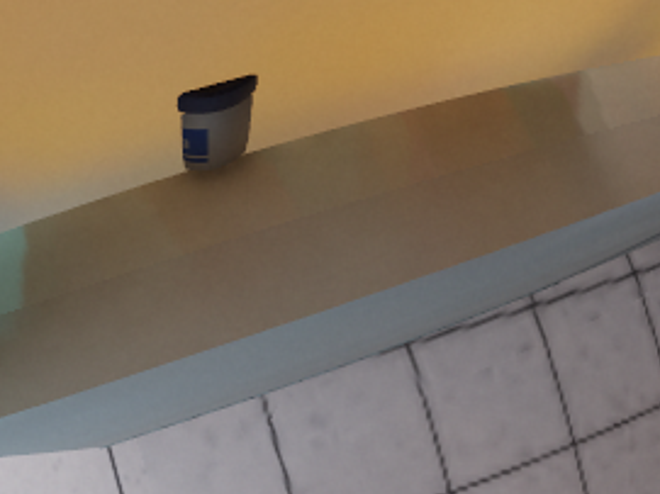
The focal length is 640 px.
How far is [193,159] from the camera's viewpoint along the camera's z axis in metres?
0.296

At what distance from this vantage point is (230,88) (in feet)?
0.802

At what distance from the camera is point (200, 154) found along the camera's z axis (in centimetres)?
29.1

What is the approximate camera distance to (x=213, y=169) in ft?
1.018
